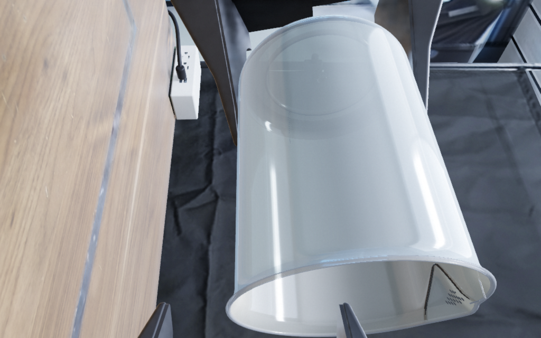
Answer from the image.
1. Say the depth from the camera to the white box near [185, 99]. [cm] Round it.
It's about 81 centimeters away.
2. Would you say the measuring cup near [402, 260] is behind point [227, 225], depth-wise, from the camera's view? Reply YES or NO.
NO.
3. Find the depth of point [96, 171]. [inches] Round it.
About 18 inches.
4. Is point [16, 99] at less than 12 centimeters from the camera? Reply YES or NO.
NO.
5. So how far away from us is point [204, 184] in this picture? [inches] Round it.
35 inches.
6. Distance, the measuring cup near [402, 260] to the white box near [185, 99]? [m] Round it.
They're about 0.76 meters apart.
